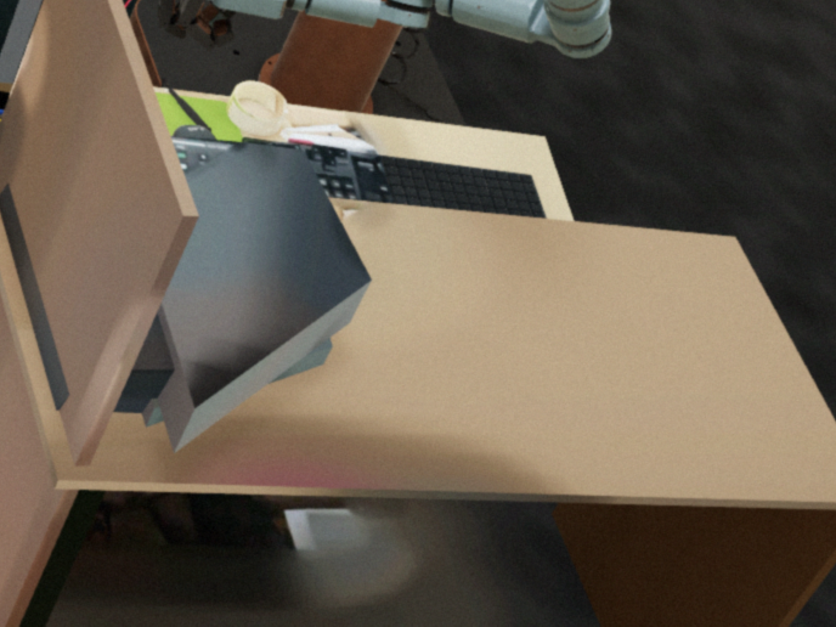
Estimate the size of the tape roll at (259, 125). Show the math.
True size ≈ 7.7 cm
Edges: (231, 95), (282, 121)
Size in the image = √((282 − 231)² + (121 − 95)²) = 57 px
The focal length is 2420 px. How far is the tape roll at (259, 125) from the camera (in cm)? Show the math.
Distance from the camera = focal length × true size / size in the image = 2420 × 7.7 / 57 = 326.9 cm
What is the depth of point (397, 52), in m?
4.061
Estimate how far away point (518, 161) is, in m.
3.407
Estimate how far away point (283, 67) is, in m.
3.803
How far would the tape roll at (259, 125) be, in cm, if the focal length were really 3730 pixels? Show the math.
Distance from the camera = focal length × true size / size in the image = 3730 × 7.7 / 57 = 503.9 cm
